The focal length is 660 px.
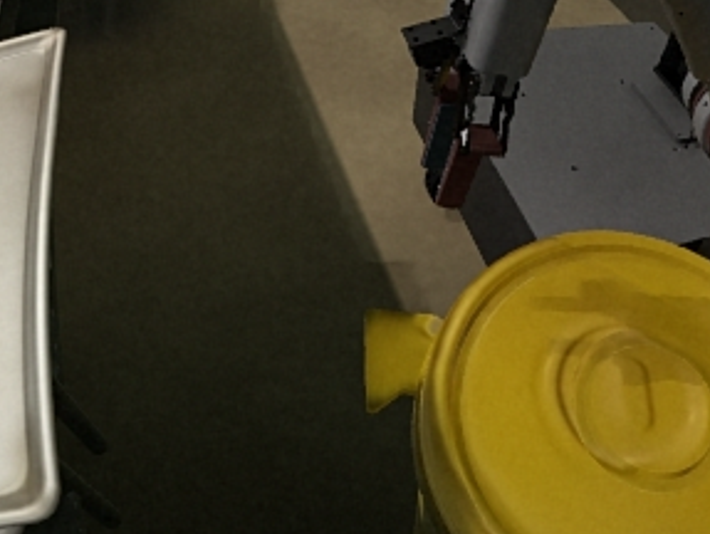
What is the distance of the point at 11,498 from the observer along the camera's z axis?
0.23 meters

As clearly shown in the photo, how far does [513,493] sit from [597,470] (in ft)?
0.25

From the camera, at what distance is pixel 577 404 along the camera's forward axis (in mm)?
548

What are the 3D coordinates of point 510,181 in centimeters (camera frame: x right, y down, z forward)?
(23.7, -13.1, 97.9)

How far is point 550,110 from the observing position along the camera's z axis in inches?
42.63

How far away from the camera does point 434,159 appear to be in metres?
0.51

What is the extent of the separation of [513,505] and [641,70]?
3.258 feet

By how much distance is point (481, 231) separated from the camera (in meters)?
1.11

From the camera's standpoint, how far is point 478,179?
3.507 feet

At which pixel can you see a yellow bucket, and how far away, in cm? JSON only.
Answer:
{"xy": [409, 352], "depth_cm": 63.8}

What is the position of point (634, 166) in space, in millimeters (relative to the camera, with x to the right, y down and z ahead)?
(459, -167, 1010)

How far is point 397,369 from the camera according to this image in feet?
2.06

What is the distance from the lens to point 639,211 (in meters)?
0.95

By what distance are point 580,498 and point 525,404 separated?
95mm
